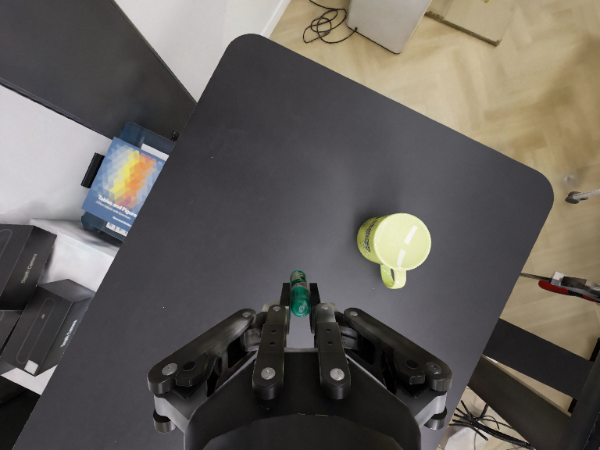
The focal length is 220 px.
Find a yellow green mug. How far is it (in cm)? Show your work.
Location: (382, 235)
Edge pixels: (377, 217), (414, 267)
Span in pixels = √((414 - 377)² + (267 - 217)²) = 62 px
True span ≈ 9.2 cm
Depth = focal length × true span / span in pixels = 220 × 9.2 / 62 = 32.6 cm
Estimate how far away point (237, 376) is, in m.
0.096
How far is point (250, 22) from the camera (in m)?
1.047
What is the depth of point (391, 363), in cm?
10.6
